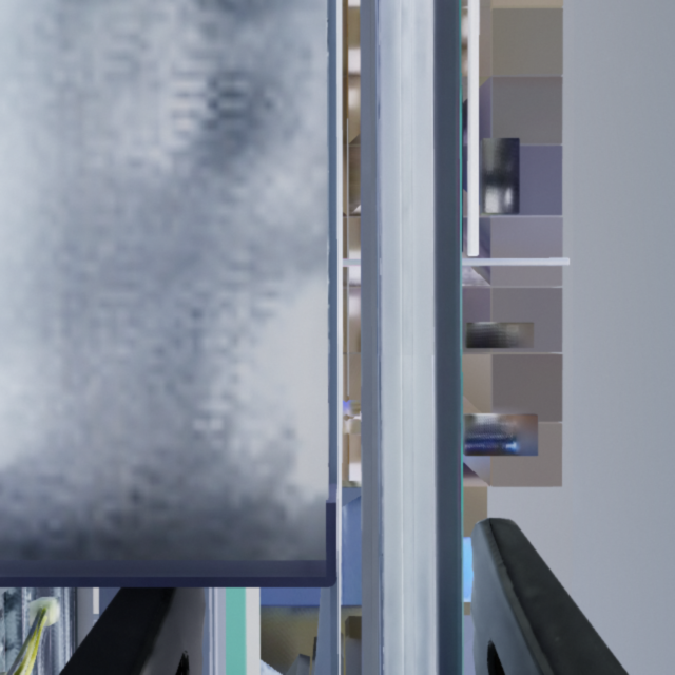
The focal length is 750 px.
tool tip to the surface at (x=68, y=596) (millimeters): 400
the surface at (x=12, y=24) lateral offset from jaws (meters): left: 0.03
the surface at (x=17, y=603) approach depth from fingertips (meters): 0.17
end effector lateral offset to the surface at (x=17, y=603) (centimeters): left: 16
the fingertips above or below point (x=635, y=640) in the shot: above
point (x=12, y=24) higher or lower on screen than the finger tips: higher
